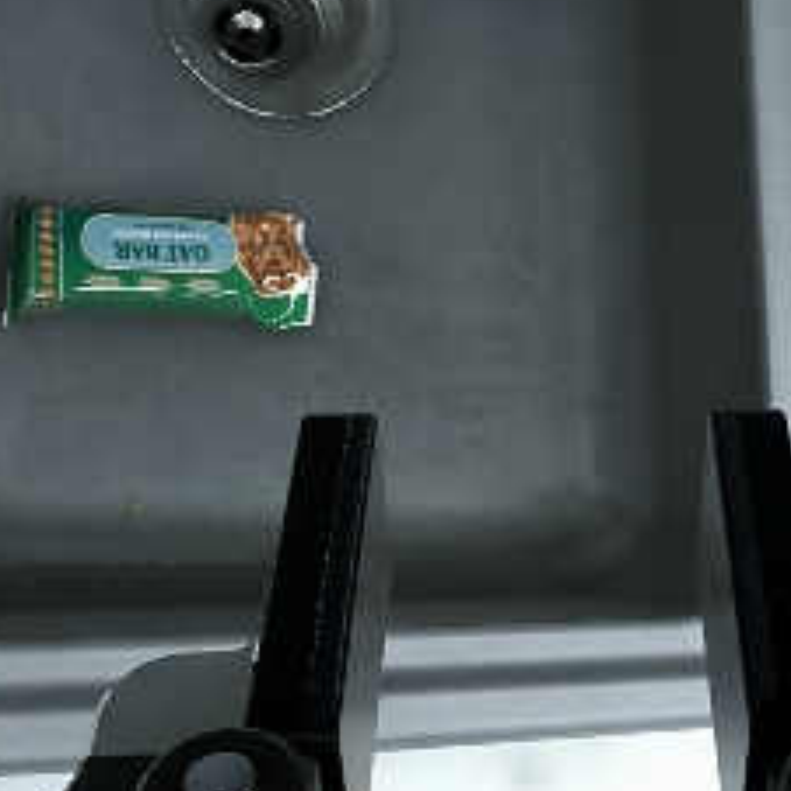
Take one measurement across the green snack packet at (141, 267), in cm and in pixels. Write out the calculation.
Actual span ≈ 12.9 cm
Edges: (11, 258), (314, 281)
Apparent span = √((314 - 11)² + (281 - 258)²) = 304 px
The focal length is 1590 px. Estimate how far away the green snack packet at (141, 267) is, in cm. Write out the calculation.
Distance from the camera = focal length × actual span / apparent span = 1590 × 12.9 / 304 = 67.5 cm
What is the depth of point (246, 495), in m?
0.687
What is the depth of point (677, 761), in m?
0.615
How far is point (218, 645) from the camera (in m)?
0.552
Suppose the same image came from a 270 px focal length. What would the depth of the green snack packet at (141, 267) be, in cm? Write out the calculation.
Distance from the camera = focal length × actual span / apparent span = 270 × 12.9 / 304 = 11.5 cm
